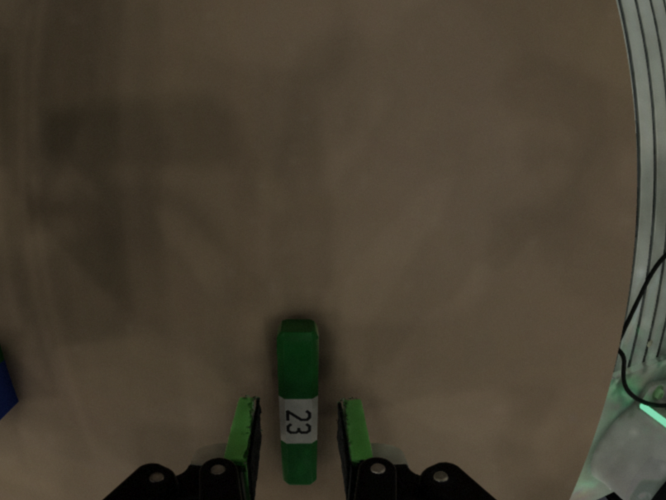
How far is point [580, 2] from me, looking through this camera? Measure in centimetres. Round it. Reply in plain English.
Relative to the camera, point [580, 2] sits at a depth of 13 centimetres.

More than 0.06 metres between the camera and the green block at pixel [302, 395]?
Yes.

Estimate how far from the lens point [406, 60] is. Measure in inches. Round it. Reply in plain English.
Point [406, 60] is at a depth of 5 inches.

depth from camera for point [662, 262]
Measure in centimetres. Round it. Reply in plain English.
Measured from the camera, point [662, 262] is 32 centimetres away.

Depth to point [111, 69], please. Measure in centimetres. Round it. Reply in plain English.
The distance from the camera to point [111, 69] is 13 centimetres.

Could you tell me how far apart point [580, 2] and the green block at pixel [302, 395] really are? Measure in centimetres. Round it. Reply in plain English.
The estimated distance from the green block at pixel [302, 395] to point [580, 2] is 22 centimetres.

